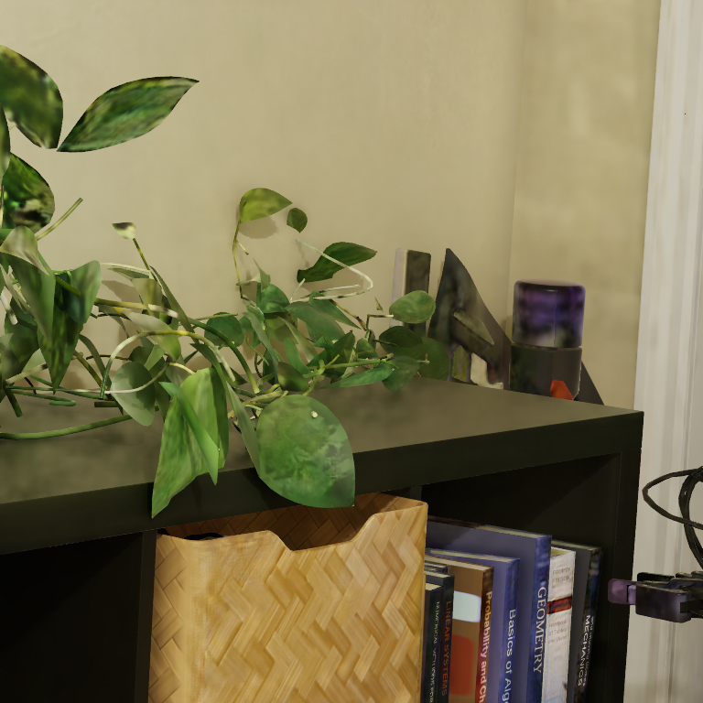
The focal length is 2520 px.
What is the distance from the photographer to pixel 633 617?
293.9 centimetres

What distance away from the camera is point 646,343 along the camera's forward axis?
2903 mm

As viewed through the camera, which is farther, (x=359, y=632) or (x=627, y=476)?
(x=627, y=476)

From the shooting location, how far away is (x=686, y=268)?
9.430 feet

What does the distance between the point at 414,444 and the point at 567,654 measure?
0.397 metres

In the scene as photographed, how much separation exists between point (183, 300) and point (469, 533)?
38.0 cm

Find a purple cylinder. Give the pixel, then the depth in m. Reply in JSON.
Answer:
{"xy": [533, 319], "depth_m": 2.808}

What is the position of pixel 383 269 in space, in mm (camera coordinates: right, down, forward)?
(37, -92, 2833)

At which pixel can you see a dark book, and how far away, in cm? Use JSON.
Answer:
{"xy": [435, 611], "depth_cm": 231.7}

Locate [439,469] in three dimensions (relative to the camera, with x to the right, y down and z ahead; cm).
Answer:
(7.9, 10.5, 225.0)

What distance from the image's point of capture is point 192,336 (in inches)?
80.49

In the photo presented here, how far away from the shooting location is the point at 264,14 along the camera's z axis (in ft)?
8.572

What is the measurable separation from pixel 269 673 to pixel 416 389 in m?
0.605

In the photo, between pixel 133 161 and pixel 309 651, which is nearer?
pixel 309 651

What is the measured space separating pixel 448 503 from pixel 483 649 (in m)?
0.268

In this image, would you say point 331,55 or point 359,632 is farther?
point 331,55

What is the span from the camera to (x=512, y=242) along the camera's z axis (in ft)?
9.948

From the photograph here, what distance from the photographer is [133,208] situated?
2488 mm

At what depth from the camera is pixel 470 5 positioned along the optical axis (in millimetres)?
2906
